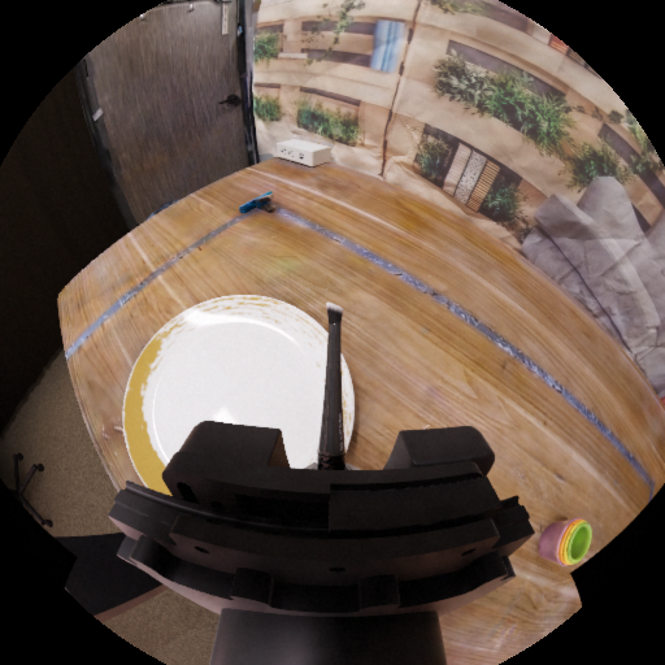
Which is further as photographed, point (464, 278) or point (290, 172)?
point (290, 172)

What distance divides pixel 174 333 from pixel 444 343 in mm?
338

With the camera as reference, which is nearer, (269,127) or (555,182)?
(555,182)

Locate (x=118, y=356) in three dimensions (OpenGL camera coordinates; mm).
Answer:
(-293, -33, -264)

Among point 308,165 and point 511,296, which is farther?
point 308,165

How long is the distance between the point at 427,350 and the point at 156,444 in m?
0.330

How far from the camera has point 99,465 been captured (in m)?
0.817

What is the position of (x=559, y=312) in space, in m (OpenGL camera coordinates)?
(0.427, 0.038, -0.348)

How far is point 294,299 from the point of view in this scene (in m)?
0.324

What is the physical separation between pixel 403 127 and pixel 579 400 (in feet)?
1.937

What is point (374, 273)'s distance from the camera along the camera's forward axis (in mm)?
356

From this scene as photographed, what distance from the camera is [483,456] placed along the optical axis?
0.041m

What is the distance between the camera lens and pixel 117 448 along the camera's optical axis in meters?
0.202

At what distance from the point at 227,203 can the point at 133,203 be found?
1450mm

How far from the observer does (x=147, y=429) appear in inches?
8.49

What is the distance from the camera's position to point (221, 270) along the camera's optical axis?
34.8 centimetres

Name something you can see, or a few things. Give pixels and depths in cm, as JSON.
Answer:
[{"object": "white box", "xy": [292, 152], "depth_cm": 55.0}, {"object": "makeup brush", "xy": [330, 457], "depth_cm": 13.2}]

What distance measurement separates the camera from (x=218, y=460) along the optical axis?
38 millimetres
